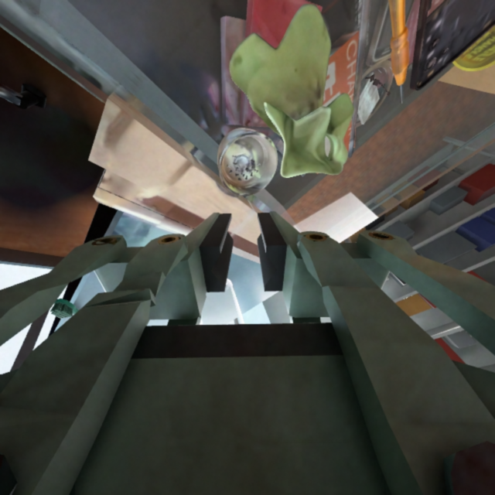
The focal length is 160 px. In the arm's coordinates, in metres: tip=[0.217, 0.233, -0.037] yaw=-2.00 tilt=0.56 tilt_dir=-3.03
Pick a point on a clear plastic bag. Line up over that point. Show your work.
Clear plastic bag: pixel (380, 101)
Spot straight below the gripper: (225, 187)
Offset right in the picture ≈ 0.157 m
Offset up in the picture ≈ 0.039 m
Picture right, in the arm's axes = (cos(yaw), sin(yaw)) = (cos(-2.00), sin(-2.00)) = (-0.416, -0.909)
Picture up, in the arm's axes = (-sin(yaw), cos(yaw)) = (0.909, -0.416)
Move = offset right × picture right + offset up × picture up = 0.157 × (-0.416, -0.909) + 0.039 × (0.909, -0.416) = (-0.030, -0.159) m
Goal = tip + move = (0.217, 0.233) + (-0.030, -0.159) = (0.187, 0.074) m
Length of the move = √((-0.030)² + (-0.159)²) = 0.162 m
Lined up before moving (within 0.02 m)? 0.162 ≥ 0.02, so no
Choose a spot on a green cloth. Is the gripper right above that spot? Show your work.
Green cloth: pixel (302, 53)
Spot straight below the gripper: (225, 187)
Offset right in the picture ≈ 0.065 m
Offset up in the picture ≈ 0.069 m
Picture right, in the arm's axes = (cos(yaw), sin(yaw)) = (cos(-2.00), sin(-2.00)) = (-0.416, -0.909)
Picture up, in the arm's axes = (-sin(yaw), cos(yaw)) = (0.909, -0.416)
Move = offset right × picture right + offset up × picture up = 0.065 × (-0.416, -0.909) + 0.069 × (0.909, -0.416) = (0.036, -0.088) m
Goal = tip + move = (0.217, 0.233) + (0.036, -0.088) = (0.253, 0.145) m
Length of the move = √(0.036² + (-0.088)²) = 0.095 m
Lined up (within 0.02 m)? 0.095 ≥ 0.02, so no
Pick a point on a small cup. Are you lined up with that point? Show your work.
Small cup: pixel (247, 142)
Spot straight below the gripper: (225, 187)
Offset right in the picture ≈ 0.025 m
Offset up in the picture ≈ 0.026 m
Picture right, in the arm's axes = (cos(yaw), sin(yaw)) = (cos(-2.00), sin(-2.00)) = (-0.416, -0.909)
Picture up, in the arm's axes = (-sin(yaw), cos(yaw)) = (0.909, -0.416)
Move = offset right × picture right + offset up × picture up = 0.025 × (-0.416, -0.909) + 0.026 × (0.909, -0.416) = (0.013, -0.034) m
Goal = tip + move = (0.217, 0.233) + (0.013, -0.034) = (0.230, 0.199) m
Length of the move = √(0.013² + (-0.034)²) = 0.036 m
Lined up (within 0.02 m)? 0.036 ≥ 0.02, so no
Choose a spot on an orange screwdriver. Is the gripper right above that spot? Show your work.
Orange screwdriver: pixel (397, 26)
Spot straight below the gripper: (225, 187)
Offset right in the picture ≈ 0.136 m
Offset up in the picture ≈ 0.079 m
Picture right, in the arm's axes = (cos(yaw), sin(yaw)) = (cos(-2.00), sin(-2.00)) = (-0.416, -0.909)
Picture up, in the arm's axes = (-sin(yaw), cos(yaw)) = (0.909, -0.416)
Move = offset right × picture right + offset up × picture up = 0.136 × (-0.416, -0.909) + 0.079 × (0.909, -0.416) = (0.015, -0.156) m
Goal = tip + move = (0.217, 0.233) + (0.015, -0.156) = (0.232, 0.077) m
Length of the move = √(0.015² + (-0.156)²) = 0.157 m
Lined up (within 0.02 m)? 0.157 ≥ 0.02, so no
